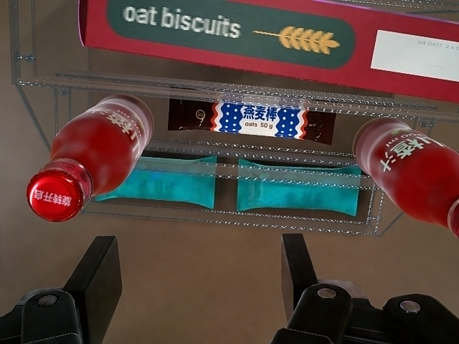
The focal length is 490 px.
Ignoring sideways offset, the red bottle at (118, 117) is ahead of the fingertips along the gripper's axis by 16.9 cm.
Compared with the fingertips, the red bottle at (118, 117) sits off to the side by 6.4 cm to the left.
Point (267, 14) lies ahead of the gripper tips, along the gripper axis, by 10.2 cm.
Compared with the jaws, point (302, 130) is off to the right.
